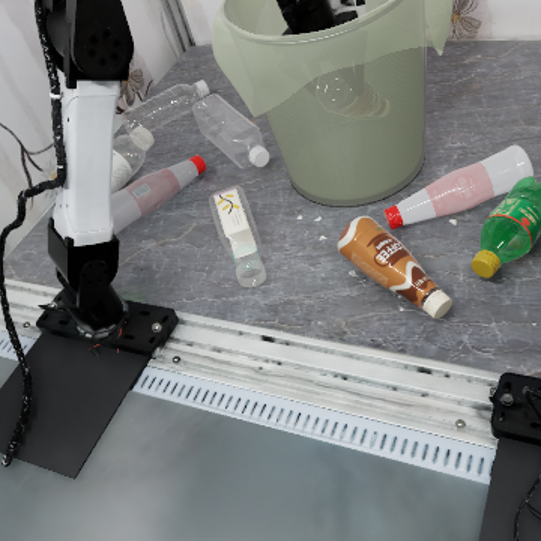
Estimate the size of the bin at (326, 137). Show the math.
Physical size ~ 21.0 cm
Opposite edges: (282, 159), (426, 114)
Size in pixels = sqrt((426 - 282)**2 + (159 - 114)**2) = 151 px
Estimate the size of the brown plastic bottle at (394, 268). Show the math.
Physical size ~ 13.8 cm
Opposite edges: (345, 227), (428, 296)
Size in pixels = sqrt((428 - 345)**2 + (296 - 227)**2) = 108 px
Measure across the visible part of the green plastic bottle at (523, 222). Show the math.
Physical size ~ 6.0 cm
Opposite edges: (498, 205), (540, 234)
Size in pixels = sqrt((540 - 498)**2 + (234 - 205)**2) = 51 px
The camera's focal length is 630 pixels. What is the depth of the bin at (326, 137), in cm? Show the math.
Depth = focal length * physical size / size in pixels = 630 * 21.0 / 151 = 87.6 cm
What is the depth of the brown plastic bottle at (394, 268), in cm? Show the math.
Depth = focal length * physical size / size in pixels = 630 * 13.8 / 108 = 80.5 cm
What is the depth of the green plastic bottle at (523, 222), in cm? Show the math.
Depth = focal length * physical size / size in pixels = 630 * 6.0 / 51 = 74.1 cm
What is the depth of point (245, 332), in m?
0.81
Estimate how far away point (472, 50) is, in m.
1.14
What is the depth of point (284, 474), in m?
0.66
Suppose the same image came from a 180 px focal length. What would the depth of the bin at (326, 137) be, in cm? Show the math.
Depth = focal length * physical size / size in pixels = 180 * 21.0 / 151 = 25.0 cm
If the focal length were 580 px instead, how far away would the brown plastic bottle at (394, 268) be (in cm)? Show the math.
Depth = focal length * physical size / size in pixels = 580 * 13.8 / 108 = 74.1 cm
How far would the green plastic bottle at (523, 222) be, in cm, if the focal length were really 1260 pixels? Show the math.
Depth = focal length * physical size / size in pixels = 1260 * 6.0 / 51 = 148.2 cm
